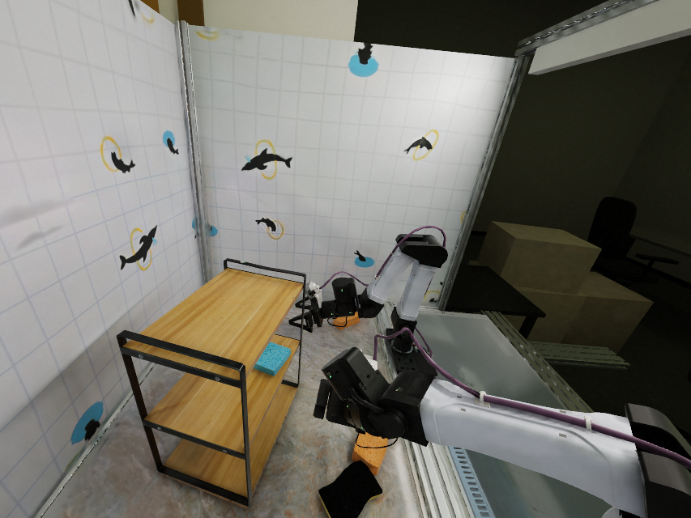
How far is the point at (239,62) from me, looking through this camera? approximately 85.2 centimeters
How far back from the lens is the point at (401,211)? approximately 110.0 centimeters
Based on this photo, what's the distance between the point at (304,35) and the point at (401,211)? approximately 73.9 centimeters
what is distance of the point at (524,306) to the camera approximately 139.6 centimeters
